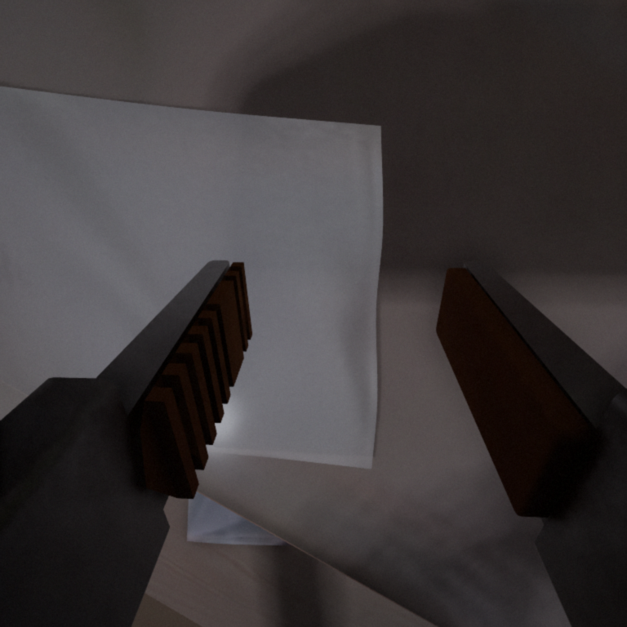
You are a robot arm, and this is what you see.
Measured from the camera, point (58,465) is 2.6 cm away.
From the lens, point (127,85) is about 9.0 cm away.
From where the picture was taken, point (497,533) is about 10.6 cm away.
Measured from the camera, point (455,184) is 9.0 cm away.
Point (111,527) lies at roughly 3.2 cm from the camera.
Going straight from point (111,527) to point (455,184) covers 9.4 cm.
